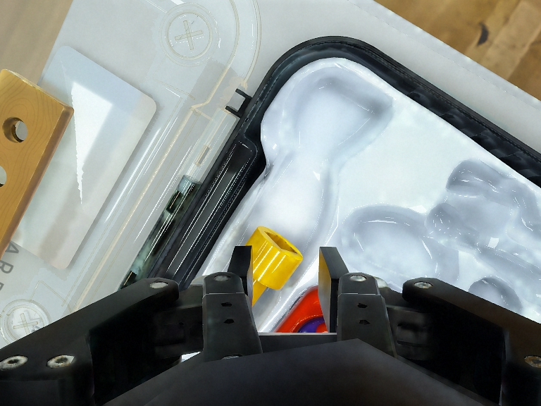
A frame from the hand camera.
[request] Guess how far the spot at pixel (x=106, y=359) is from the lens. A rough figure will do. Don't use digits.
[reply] Twelve centimetres.
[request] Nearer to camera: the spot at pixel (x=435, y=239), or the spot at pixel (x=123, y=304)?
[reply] The spot at pixel (x=123, y=304).
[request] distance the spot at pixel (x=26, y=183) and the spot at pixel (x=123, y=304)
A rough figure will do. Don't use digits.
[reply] Eighteen centimetres.
